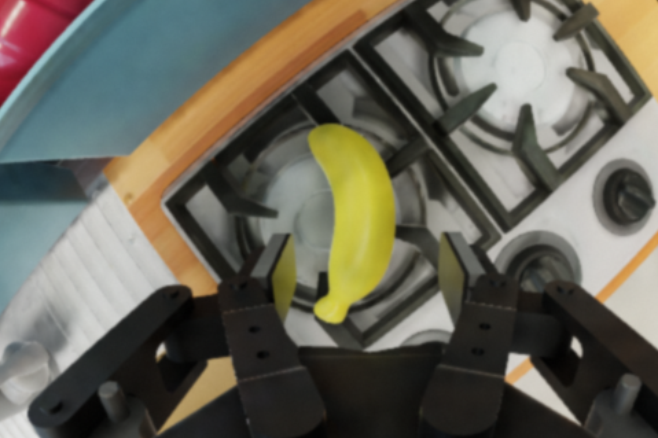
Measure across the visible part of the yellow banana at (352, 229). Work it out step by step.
True span ≈ 7.9 cm
Edge pixels: (350, 129), (355, 300)
Apparent span = √((355 − 350)² + (300 − 129)²) = 171 px
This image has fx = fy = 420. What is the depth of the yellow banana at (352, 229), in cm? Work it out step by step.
Depth = focal length × true span / apparent span = 420 × 7.9 / 171 = 19.4 cm
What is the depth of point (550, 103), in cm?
22.4
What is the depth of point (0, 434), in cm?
25.0
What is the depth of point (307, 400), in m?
0.061
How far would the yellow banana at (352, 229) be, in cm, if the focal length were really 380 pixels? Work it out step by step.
Depth = focal length × true span / apparent span = 380 × 7.9 / 171 = 17.6 cm
